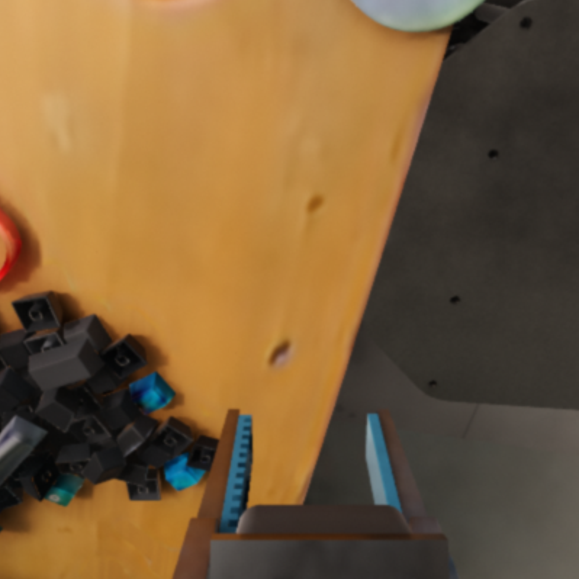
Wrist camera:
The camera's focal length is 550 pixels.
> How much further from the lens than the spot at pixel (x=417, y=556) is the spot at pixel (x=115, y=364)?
21.9 cm
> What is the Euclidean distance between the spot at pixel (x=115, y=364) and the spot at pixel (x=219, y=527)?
17.0 cm
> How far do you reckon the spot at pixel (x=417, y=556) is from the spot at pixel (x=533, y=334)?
74.3 cm
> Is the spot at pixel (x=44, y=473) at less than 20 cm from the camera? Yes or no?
no
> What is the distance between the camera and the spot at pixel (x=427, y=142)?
60.2 cm
